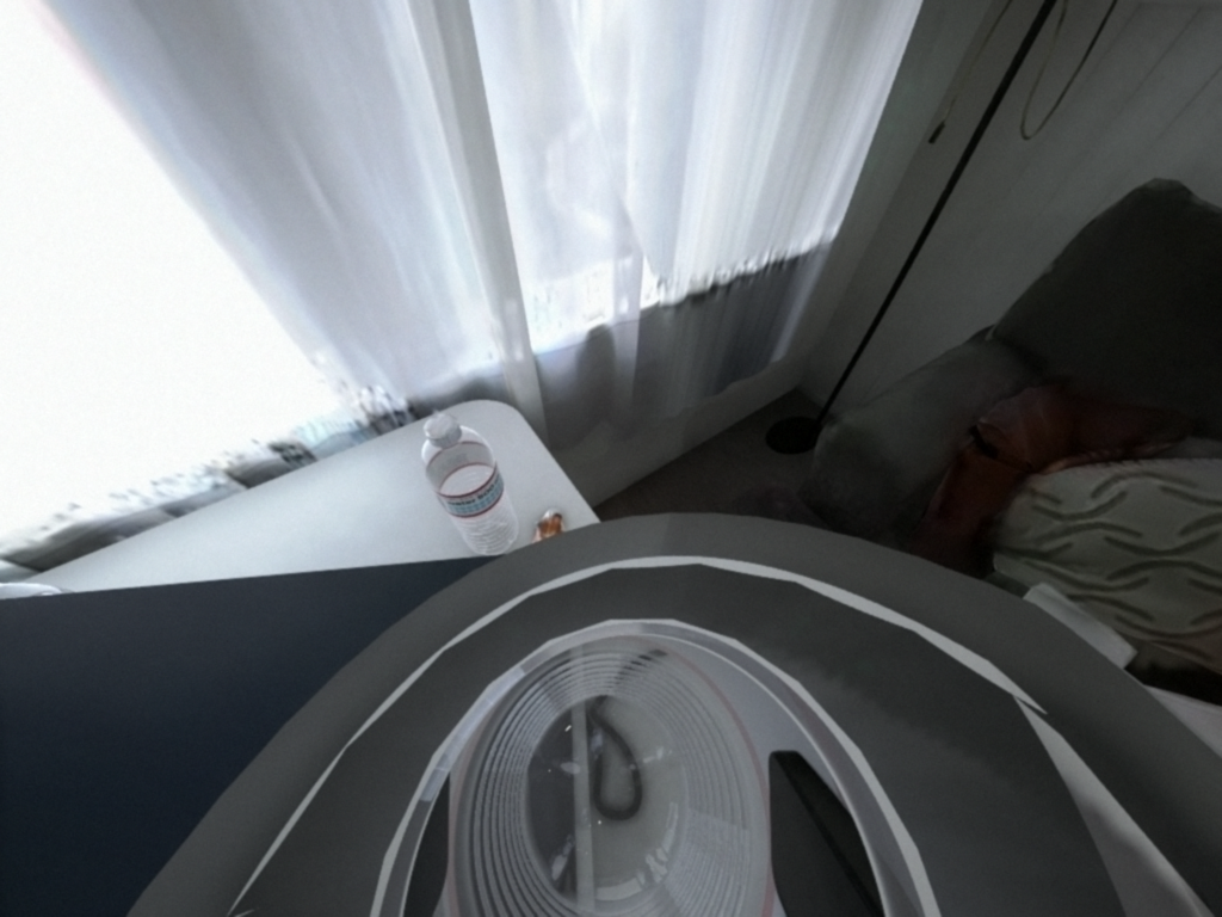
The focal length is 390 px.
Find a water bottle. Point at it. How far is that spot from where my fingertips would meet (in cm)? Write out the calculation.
Where the fingertips would meet: at (613, 789), depth ≈ 7.1 cm
Water bottle: at (470, 485), depth ≈ 34.8 cm
Forward = object depth - fingertip depth = 34.8 - 7.1 = 27.7 cm
Right of the fingertips ≈ -12.4 cm
Down from the fingertips ≈ -3.6 cm
Total distance = √(forward² + right² + down²) = √(27.7² + (-12.4)² + (-3.6)²) = 30.6 cm
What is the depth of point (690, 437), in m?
1.451
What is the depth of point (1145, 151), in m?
0.789
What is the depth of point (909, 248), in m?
1.184
